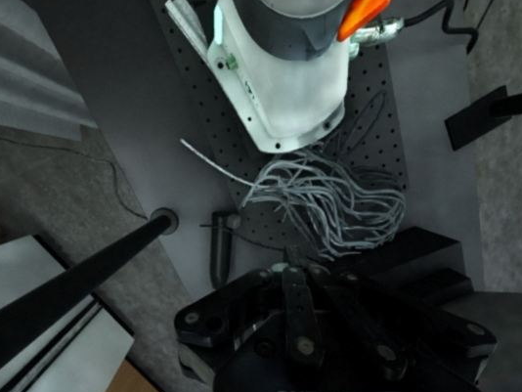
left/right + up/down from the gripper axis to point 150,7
Left by 7.3 inches, then up by 11.1 inches.
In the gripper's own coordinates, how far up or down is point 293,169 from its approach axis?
Up by 2.0 inches.
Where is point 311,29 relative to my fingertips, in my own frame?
Right by 0.6 inches, then up by 7.0 inches, then forward by 2.7 inches.
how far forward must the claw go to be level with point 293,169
9.1 inches.
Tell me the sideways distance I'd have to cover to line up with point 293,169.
Right by 1.5 inches.
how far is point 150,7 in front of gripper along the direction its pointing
9.4 inches.
